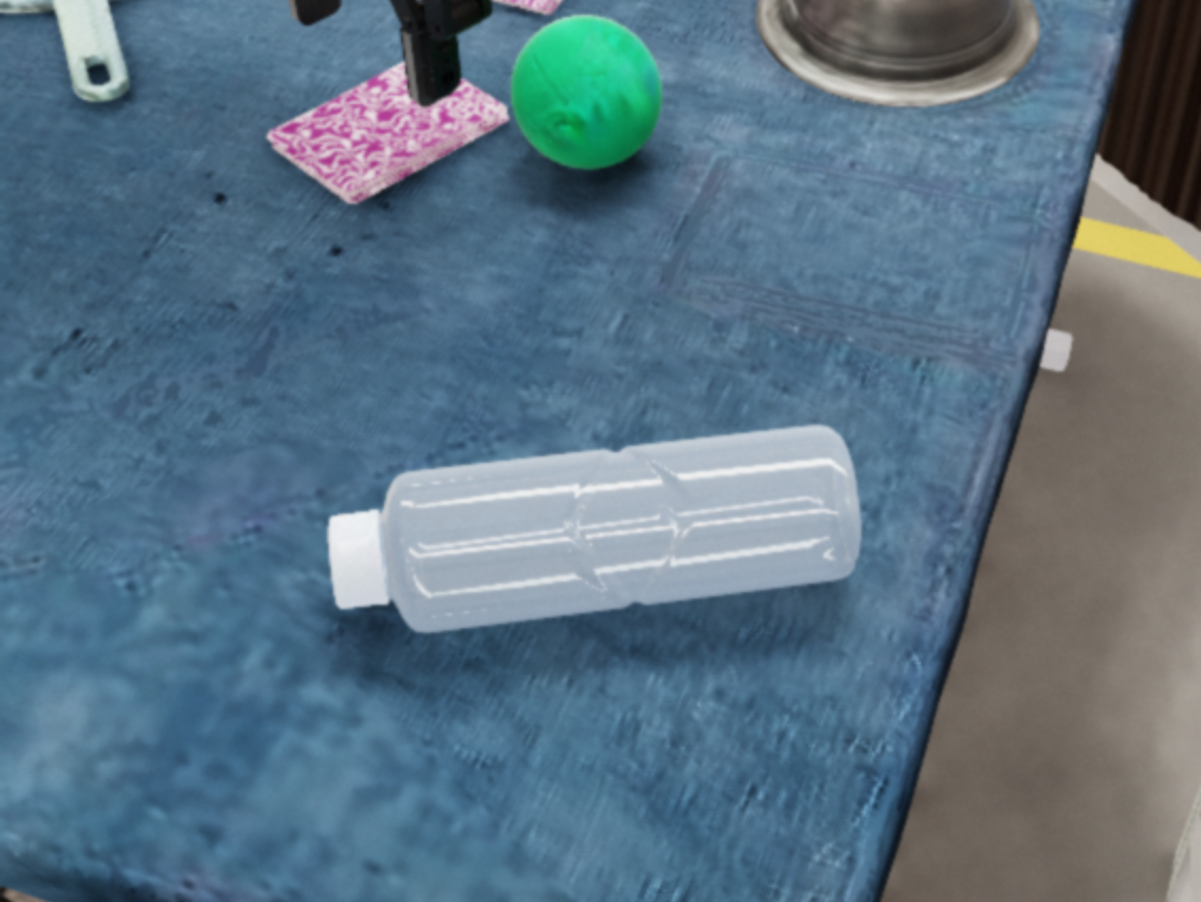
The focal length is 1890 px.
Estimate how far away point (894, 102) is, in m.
0.862
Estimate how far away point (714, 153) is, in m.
0.834
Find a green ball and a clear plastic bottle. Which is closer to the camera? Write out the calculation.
Green ball: at (567, 88), depth ≈ 77.5 cm
Clear plastic bottle: at (597, 523), depth ≈ 62.5 cm
Compare the depths: 62.5 < 77.5
Answer: clear plastic bottle
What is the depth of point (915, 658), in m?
0.655
